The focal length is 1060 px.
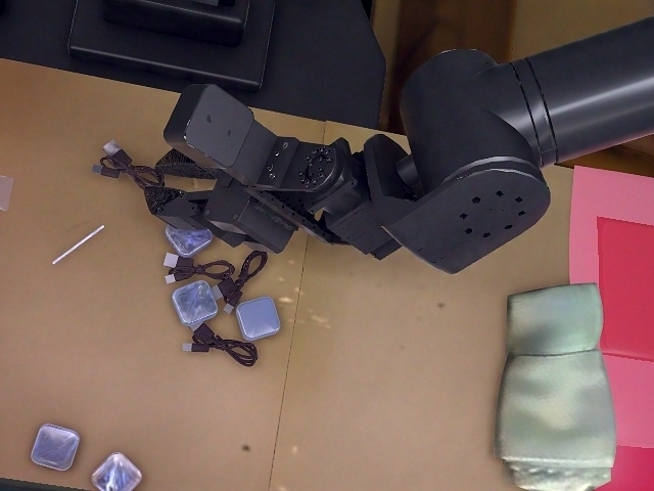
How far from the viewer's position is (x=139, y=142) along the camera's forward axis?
999 mm

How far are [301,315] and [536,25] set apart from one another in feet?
1.638

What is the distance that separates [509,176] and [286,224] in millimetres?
214

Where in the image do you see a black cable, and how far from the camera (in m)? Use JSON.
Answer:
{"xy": [111, 151], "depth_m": 0.943}

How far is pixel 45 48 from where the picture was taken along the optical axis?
1.362 m

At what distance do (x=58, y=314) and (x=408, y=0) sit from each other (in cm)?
98.2

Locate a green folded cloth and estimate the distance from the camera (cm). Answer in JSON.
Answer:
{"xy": [556, 377], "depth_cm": 100.4}

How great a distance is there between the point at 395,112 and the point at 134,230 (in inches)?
31.37

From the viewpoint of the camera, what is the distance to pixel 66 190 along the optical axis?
0.979 meters

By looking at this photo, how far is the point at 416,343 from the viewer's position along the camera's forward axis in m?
1.009

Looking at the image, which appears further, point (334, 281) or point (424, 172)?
point (334, 281)

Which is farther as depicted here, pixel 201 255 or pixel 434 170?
pixel 201 255

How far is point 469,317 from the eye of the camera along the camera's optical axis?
1.022 metres

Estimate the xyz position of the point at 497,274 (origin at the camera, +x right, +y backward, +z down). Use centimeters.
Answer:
(16.6, -103.4, 2.8)

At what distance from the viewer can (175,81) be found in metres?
1.383

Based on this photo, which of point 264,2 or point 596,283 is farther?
point 264,2

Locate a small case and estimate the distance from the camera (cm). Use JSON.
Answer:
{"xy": [257, 325], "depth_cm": 97.2}

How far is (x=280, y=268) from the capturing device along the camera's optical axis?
1000 mm

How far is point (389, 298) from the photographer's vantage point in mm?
1012

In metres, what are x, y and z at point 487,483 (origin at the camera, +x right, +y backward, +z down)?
(0.151, -0.997, 0.223)
